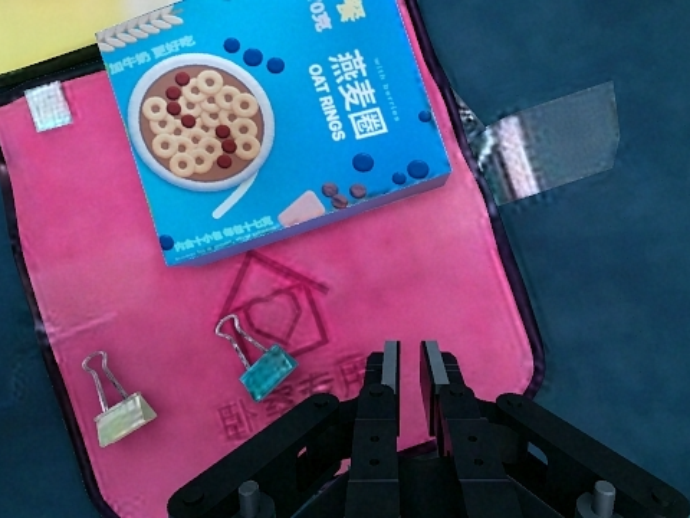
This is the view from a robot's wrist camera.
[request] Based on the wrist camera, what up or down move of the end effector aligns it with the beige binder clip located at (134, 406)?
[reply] 6.8 cm down
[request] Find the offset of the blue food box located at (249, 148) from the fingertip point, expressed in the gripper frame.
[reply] 8.5 cm to the left, 8.4 cm up, 8.7 cm forward
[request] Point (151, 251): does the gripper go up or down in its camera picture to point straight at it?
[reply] up
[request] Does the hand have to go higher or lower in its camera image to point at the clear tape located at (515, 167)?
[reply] up
